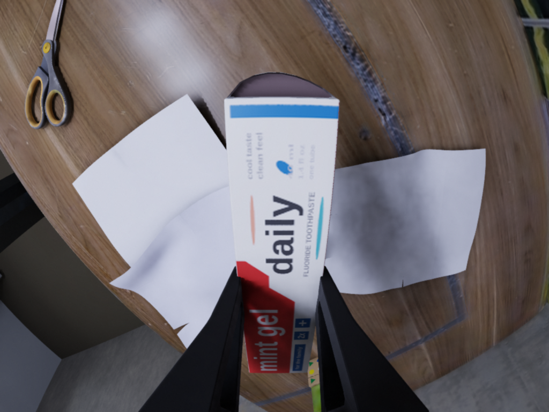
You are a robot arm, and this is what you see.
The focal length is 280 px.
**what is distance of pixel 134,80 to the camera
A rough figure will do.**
27 centimeters

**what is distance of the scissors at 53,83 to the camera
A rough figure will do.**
25 centimeters

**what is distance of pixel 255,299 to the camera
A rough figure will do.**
12 centimeters

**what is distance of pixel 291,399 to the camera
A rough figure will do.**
54 centimeters

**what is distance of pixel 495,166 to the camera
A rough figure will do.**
31 centimeters

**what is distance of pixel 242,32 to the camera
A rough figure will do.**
25 centimeters

